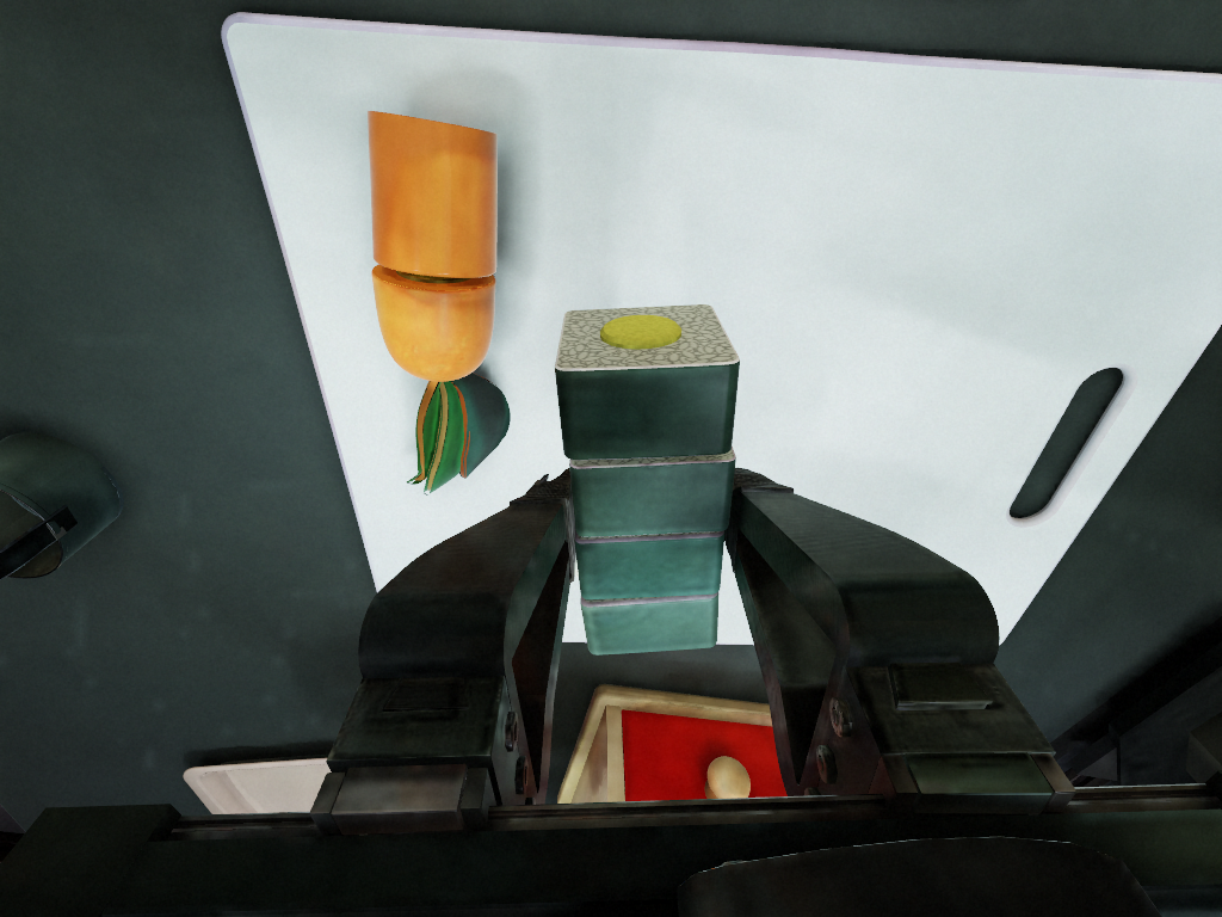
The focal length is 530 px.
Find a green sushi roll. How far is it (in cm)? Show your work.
Pixel: (609, 362)
Edges: (556, 386), (738, 378)
Apparent size = sqrt((738 - 556)**2 + (386 - 378)**2) = 182 px
True size ~ 3.6 cm
Distance = focal length * true size / apparent size = 530 * 3.6 / 182 = 10.5 cm
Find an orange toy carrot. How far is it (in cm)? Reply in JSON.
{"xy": [436, 351], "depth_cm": 17.2}
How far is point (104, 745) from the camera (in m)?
0.366
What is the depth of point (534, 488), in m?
0.125
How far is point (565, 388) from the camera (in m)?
0.106
